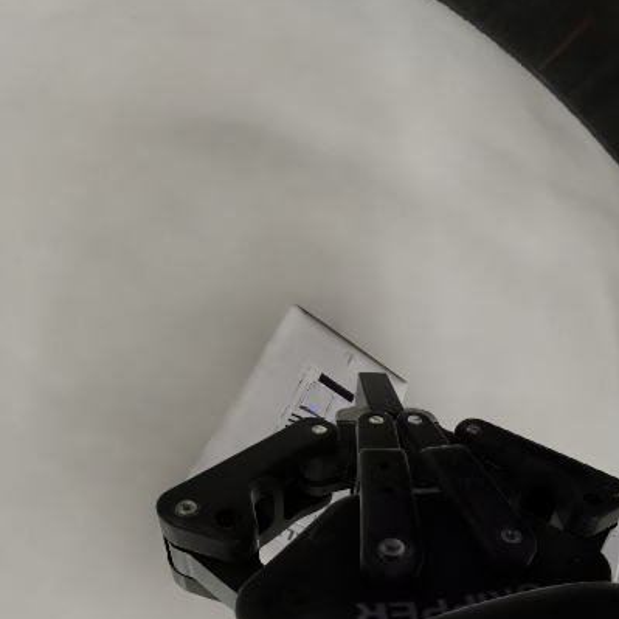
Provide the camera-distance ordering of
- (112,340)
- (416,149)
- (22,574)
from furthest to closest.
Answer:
(416,149) → (112,340) → (22,574)

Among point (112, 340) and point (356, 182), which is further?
point (356, 182)

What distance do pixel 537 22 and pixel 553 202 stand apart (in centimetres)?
68.2

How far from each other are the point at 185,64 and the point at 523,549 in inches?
13.35

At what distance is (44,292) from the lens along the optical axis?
0.162 m

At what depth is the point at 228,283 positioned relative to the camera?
20.3cm

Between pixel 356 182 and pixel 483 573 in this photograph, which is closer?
pixel 483 573

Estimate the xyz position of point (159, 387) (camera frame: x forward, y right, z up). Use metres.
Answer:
(0.167, -0.064, -0.032)

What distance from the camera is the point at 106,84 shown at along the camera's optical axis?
231 mm

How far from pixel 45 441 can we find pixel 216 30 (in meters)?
0.348

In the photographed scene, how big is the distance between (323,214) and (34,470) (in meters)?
0.206

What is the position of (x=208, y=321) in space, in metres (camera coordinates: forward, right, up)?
(0.189, -0.047, -0.005)

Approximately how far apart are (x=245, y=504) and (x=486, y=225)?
318mm

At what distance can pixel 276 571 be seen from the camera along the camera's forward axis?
0.223 feet

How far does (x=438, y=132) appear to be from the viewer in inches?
14.63

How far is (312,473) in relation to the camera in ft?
0.378

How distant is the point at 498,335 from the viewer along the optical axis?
0.895 feet

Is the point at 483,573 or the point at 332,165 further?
the point at 332,165

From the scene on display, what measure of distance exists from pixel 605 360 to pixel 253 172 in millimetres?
363

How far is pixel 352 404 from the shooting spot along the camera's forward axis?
0.194 m

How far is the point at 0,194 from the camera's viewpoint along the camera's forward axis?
0.558 ft

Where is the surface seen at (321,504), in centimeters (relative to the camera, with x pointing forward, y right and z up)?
(11.7, 0.4, -6.0)

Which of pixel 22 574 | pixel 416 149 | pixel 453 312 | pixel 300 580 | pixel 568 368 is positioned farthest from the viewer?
pixel 416 149
